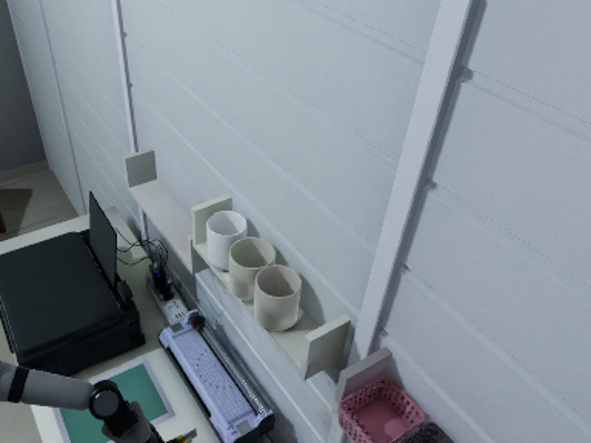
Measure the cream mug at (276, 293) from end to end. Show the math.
Actual span ~ 12.4 cm
Edge pixels: (272, 330), (280, 264)
Span in the image = sqrt((280 - 272)**2 + (330 - 264)**2) = 66 px
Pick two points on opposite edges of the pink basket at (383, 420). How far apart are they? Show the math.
Actual span ~ 11.3 cm
Edge pixels: (351, 439), (404, 393)
Span in the image = sqrt((404 - 351)**2 + (439 - 393)**2) = 70 px
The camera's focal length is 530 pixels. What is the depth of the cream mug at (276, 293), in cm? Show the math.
Distance from the camera = focal length * actual span / span in the image = 530 * 12.4 / 66 = 99.6 cm
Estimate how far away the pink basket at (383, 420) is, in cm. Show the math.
Distance from the camera = focal length * actual span / span in the image = 530 * 11.3 / 70 = 85.6 cm
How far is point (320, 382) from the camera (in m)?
1.075
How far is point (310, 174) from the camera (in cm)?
86.3
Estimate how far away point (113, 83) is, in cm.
165.8
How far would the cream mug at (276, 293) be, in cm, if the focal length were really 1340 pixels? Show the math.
Distance from the camera = focal length * actual span / span in the image = 1340 * 12.4 / 66 = 251.8 cm
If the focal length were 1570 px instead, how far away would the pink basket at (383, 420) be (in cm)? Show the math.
Distance from the camera = focal length * actual span / span in the image = 1570 * 11.3 / 70 = 253.4 cm
